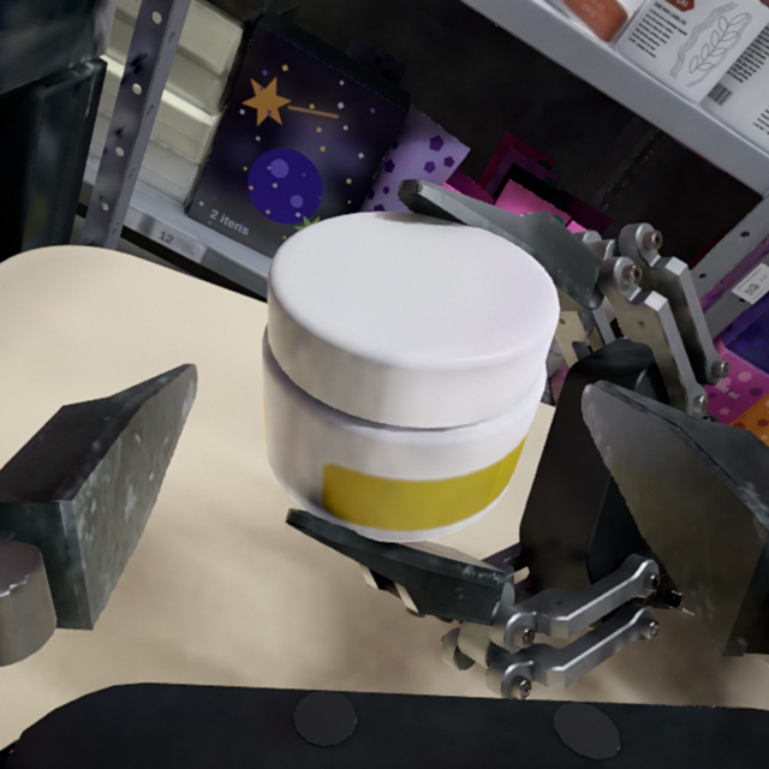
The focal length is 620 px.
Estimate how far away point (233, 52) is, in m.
0.615
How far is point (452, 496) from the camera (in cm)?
12.4
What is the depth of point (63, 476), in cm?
7.9
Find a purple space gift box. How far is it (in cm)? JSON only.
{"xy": [322, 106], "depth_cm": 62.2}
